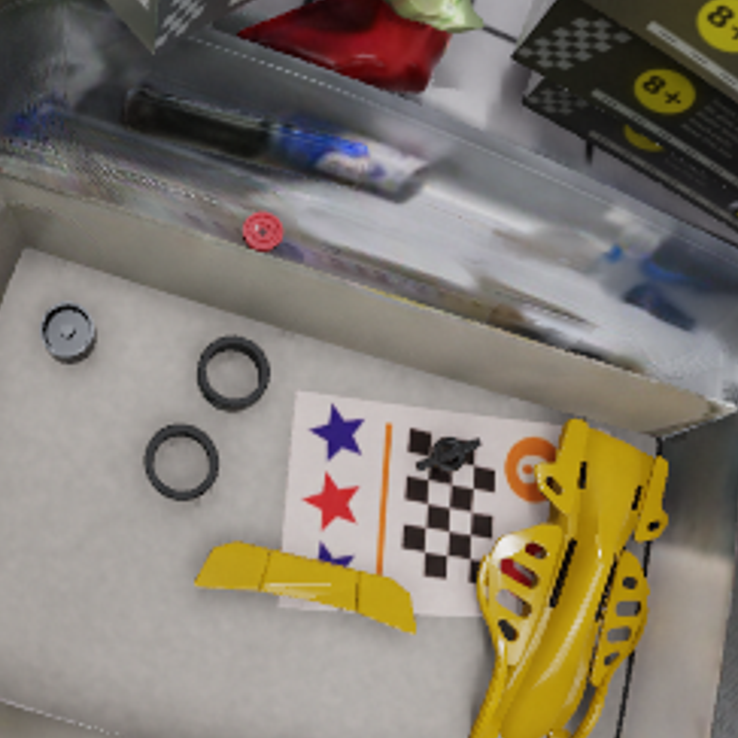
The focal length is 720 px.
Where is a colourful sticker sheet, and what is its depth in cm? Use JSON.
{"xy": [432, 548], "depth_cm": 20.9}
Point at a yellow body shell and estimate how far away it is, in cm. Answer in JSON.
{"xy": [611, 484], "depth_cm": 22.5}
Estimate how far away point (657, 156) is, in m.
0.287
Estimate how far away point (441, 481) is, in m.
0.217
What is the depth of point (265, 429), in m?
0.202
